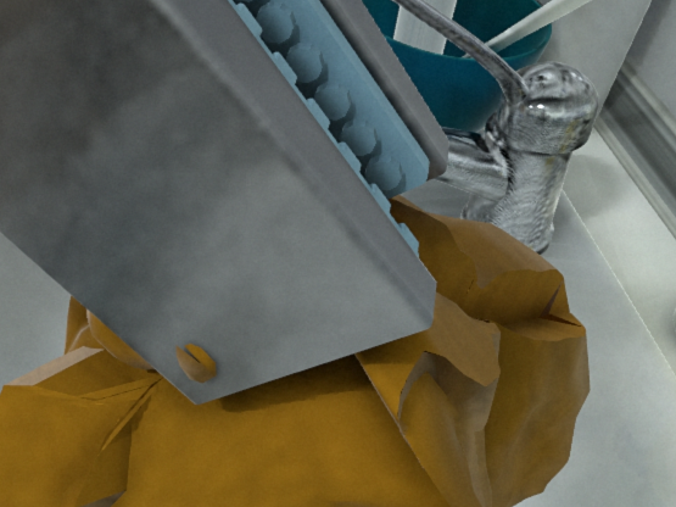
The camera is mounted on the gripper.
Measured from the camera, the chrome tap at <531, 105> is forty-four centimetres away.
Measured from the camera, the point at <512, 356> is eleven centimetres away.
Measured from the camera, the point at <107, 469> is eight centimetres away.
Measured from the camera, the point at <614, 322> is forty-seven centimetres away.
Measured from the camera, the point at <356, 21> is seven centimetres away.
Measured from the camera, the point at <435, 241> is ten centimetres away.
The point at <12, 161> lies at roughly six centimetres from the camera.
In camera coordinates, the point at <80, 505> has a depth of eight centimetres.
